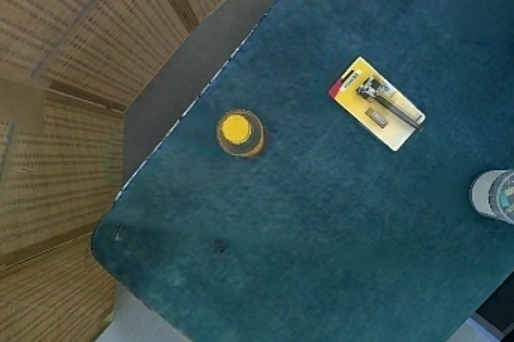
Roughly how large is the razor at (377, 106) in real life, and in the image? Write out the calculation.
True size ≈ 19.4 cm
Opposite edges: (337, 71), (412, 137)
Apparent size = √((412 − 337)² + (137 − 71)²) = 100 px
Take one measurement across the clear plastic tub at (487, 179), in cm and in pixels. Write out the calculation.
True size ≈ 8.6 cm
Opposite edges: (482, 215), (491, 170)
Apparent size = √((491 − 482)² + (215 − 170)²) = 46 px
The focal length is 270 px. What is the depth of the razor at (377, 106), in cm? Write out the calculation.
Depth = focal length × true size / apparent size = 270 × 19.4 / 100 = 52.4 cm
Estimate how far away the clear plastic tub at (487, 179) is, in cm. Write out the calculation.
Depth = focal length × true size / apparent size = 270 × 8.6 / 46 = 50.5 cm
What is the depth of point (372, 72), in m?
0.514
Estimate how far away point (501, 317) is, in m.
0.558
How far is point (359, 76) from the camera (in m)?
0.514
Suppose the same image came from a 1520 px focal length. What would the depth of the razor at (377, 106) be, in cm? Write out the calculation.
Depth = focal length × true size / apparent size = 1520 × 19.4 / 100 = 294.9 cm
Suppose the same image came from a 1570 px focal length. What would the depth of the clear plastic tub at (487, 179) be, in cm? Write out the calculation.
Depth = focal length × true size / apparent size = 1570 × 8.6 / 46 = 293.5 cm
